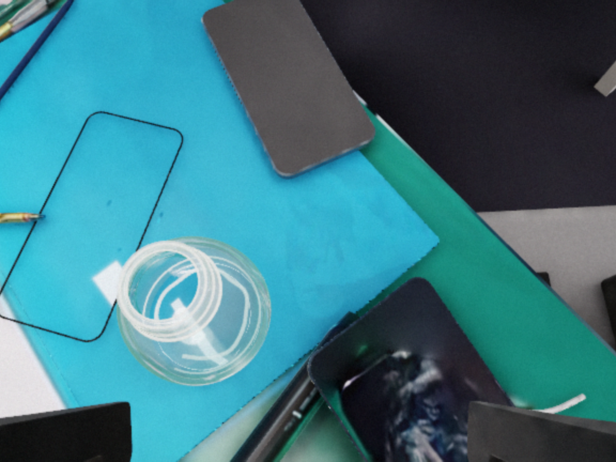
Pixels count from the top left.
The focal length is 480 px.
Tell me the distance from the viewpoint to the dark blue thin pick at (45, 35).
The depth is 361mm.
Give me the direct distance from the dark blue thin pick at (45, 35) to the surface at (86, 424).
Roughly 354mm.
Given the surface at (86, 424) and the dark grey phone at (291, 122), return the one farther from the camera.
The dark grey phone at (291, 122) is deeper.
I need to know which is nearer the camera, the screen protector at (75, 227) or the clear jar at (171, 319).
The clear jar is in front.
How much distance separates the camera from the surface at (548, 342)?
282mm.
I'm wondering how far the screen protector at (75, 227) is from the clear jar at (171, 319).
I get 143mm.
